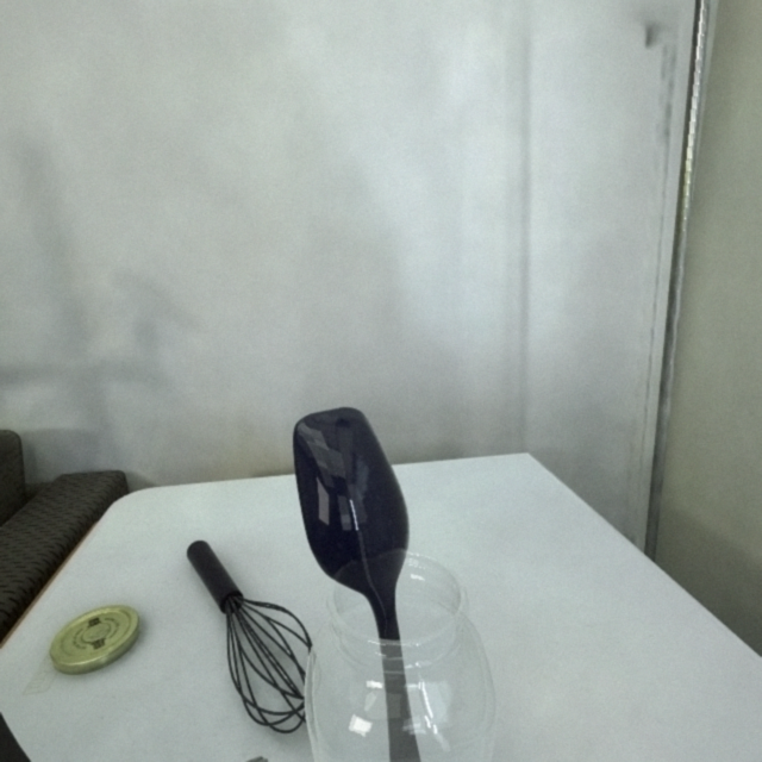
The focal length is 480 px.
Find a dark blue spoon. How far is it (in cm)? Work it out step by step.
Location: (342, 466)
Edge pixels: (307, 536), (408, 515)
Size in pixels = √((408 - 307)² + (536 - 515)²) = 103 px
Real size ≈ 4.9 cm
Depth = focal length × real size / size in pixels = 480 × 4.9 / 103 = 22.8 cm
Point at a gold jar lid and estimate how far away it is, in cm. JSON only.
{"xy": [82, 647], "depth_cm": 38.8}
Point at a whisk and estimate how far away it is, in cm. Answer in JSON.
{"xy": [218, 587], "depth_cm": 42.4}
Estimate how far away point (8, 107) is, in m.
0.71
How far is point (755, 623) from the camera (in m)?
0.82
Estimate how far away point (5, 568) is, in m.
0.59
